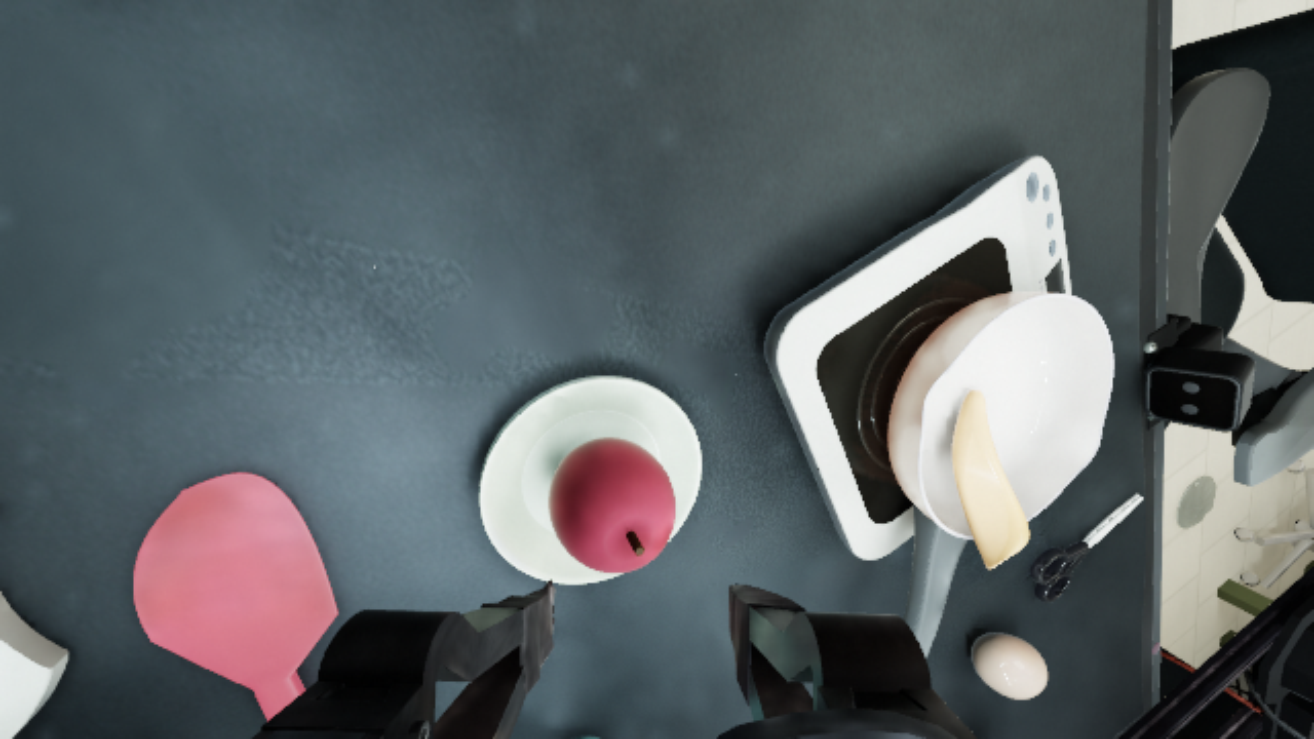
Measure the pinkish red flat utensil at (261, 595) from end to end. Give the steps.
Real size: about 7.3 cm
Edges: (154, 523), (321, 636)
Apparent size = sqrt((321 - 154)^2 + (636 - 523)^2) = 202 px
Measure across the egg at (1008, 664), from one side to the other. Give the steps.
Real size: about 4.0 cm
Edges: (993, 688), (1025, 640)
Apparent size = sqrt((1025 - 993)^2 + (688 - 640)^2) = 58 px
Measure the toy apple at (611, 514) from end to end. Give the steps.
Real size: about 5.0 cm
Edges: (611, 437), (611, 572)
Apparent size = 572 - 437 = 135 px
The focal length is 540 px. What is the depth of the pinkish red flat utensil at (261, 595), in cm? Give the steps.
Distance from the camera = focal length * real size / apparent size = 540 * 7.3 / 202 = 19.5 cm
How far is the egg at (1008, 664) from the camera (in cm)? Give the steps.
Distance from the camera = focal length * real size / apparent size = 540 * 4.0 / 58 = 37.2 cm
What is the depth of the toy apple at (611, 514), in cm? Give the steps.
Distance from the camera = focal length * real size / apparent size = 540 * 5.0 / 135 = 20.0 cm
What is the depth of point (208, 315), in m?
0.176
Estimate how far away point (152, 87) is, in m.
0.156
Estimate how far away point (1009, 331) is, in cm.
26.0
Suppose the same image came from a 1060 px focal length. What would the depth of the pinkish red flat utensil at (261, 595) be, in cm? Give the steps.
Distance from the camera = focal length * real size / apparent size = 1060 * 7.3 / 202 = 38.3 cm
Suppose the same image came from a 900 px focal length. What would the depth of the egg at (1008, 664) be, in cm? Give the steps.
Distance from the camera = focal length * real size / apparent size = 900 * 4.0 / 58 = 62.1 cm
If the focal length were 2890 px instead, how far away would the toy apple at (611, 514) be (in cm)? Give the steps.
Distance from the camera = focal length * real size / apparent size = 2890 * 5.0 / 135 = 107.0 cm
